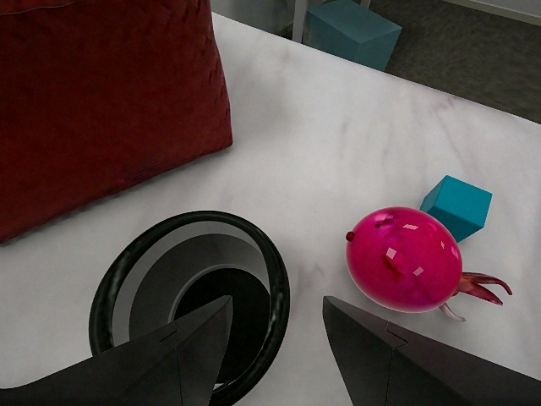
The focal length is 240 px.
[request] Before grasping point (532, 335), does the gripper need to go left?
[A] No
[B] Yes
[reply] [A]
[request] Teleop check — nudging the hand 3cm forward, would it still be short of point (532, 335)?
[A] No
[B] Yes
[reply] [B]
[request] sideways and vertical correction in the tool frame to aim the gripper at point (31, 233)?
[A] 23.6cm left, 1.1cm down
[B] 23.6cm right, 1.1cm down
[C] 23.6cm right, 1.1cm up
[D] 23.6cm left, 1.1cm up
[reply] [A]
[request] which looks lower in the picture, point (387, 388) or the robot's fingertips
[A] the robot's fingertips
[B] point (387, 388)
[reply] [B]
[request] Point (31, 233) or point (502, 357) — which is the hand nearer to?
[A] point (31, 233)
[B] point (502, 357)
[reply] [B]
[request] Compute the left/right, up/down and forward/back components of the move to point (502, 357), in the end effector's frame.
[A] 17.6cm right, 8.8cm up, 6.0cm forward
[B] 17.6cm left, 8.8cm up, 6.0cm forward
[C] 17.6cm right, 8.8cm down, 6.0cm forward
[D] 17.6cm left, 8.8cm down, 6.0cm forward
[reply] [C]
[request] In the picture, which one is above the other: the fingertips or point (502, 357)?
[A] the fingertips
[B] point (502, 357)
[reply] [A]
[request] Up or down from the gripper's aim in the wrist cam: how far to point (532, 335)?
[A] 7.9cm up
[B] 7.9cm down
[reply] [B]
